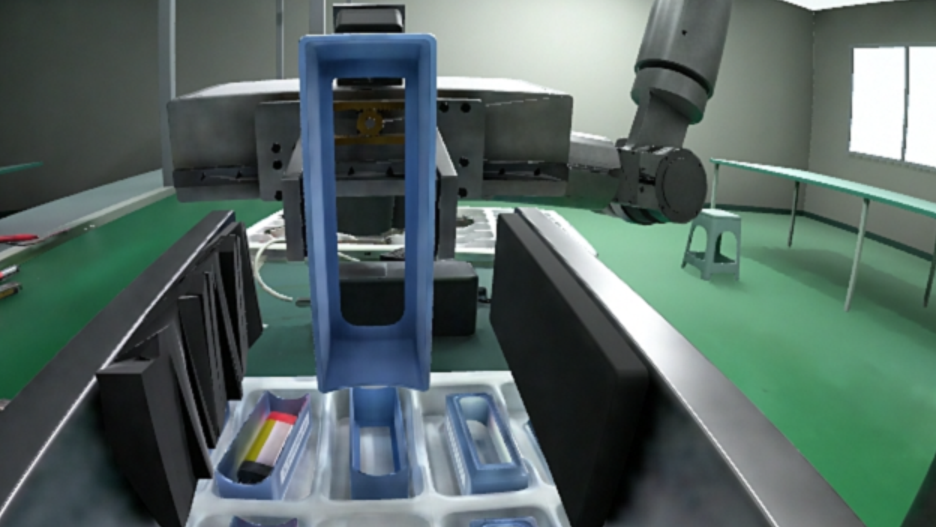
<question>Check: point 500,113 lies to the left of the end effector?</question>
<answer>Nope</answer>
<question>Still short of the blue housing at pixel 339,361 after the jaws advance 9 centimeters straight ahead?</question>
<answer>Nope</answer>
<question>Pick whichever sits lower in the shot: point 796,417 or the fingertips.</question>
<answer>Point 796,417.</answer>
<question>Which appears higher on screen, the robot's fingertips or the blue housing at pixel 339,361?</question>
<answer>The robot's fingertips.</answer>
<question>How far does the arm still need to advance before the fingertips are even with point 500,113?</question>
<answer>133 millimeters forward.</answer>
